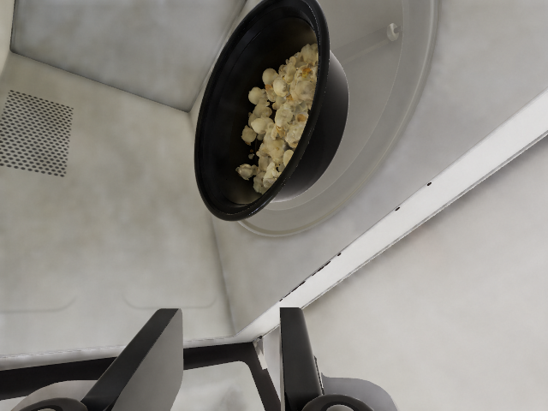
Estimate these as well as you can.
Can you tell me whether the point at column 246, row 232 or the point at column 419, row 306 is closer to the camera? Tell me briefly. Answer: The point at column 419, row 306 is closer.
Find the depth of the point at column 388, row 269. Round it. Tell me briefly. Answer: 0.26 metres, roughly.
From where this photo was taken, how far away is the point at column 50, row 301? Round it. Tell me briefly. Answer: Around 0.24 metres.
